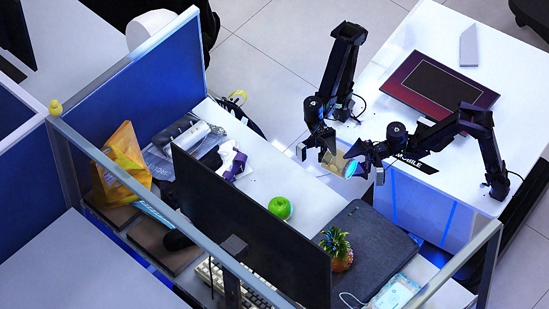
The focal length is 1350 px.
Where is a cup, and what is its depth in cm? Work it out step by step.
Position in the image: (343, 167)
Opposite edges: (324, 155), (354, 171)
Size in pixels = √((354 − 324)² + (171 − 155)²) = 34 px
Physical size ≈ 11.2 cm
Depth = focal length × physical size ÷ size in pixels = 1350 × 11.2 ÷ 34 = 444.7 cm
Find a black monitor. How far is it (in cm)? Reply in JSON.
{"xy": [234, 218], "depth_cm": 389.6}
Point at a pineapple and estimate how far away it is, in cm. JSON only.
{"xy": [342, 257], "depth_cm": 416.6}
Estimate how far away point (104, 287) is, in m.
4.266
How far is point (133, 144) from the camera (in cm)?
430.1
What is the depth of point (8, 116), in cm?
435.4
